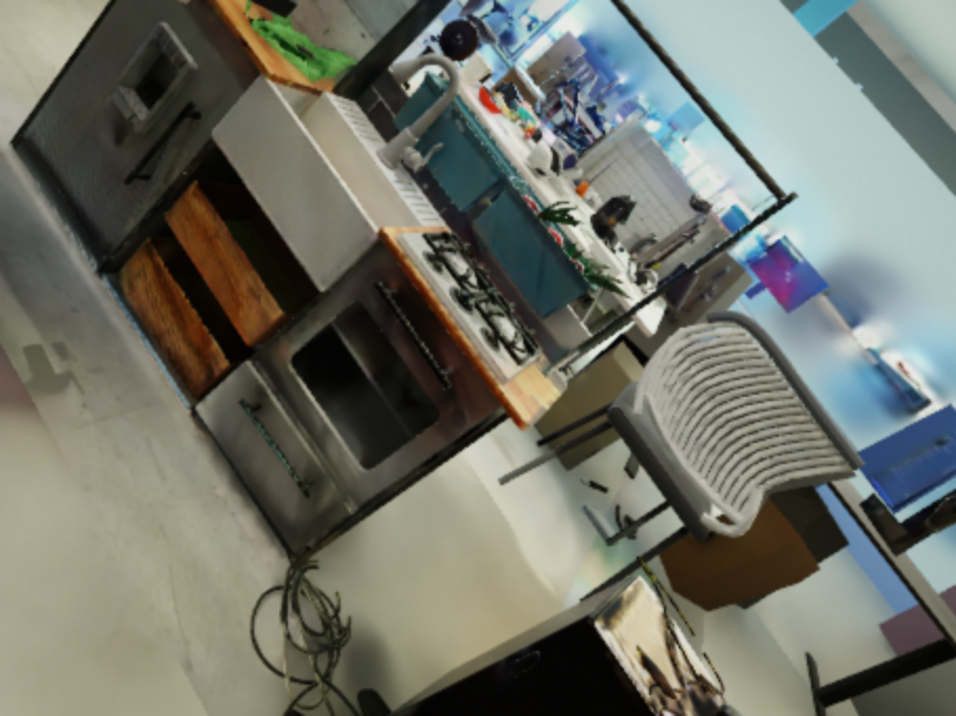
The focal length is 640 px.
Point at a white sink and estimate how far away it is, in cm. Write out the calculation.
Location: (318, 217)
Edges: (236, 102), (352, 266)
Apparent size = sqrt((352 - 236)^2 + (266 - 102)^2) = 201 px
True size: about 35.3 cm
Depth = focal length * true size / apparent size = 640 * 35.3 / 201 = 112.4 cm
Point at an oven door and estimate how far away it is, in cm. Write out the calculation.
Location: (402, 358)
Edges: (319, 304), (429, 455)
Apparent size = sqrt((429 - 319)^2 + (455 - 304)^2) = 187 px
True size: about 32.4 cm
Depth = focal length * true size / apparent size = 640 * 32.4 / 187 = 110.9 cm
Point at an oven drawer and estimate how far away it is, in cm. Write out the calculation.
Location: (284, 454)
Edges: (221, 382), (323, 531)
Apparent size = sqrt((323 - 221)^2 + (531 - 382)^2) = 181 px
True size: about 33.2 cm
Depth = focal length * true size / apparent size = 640 * 33.2 / 181 = 117.4 cm
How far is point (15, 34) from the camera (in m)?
1.566
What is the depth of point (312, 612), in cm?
119.6
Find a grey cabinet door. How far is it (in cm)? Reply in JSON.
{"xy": [156, 95], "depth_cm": 121.1}
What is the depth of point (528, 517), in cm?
203.8
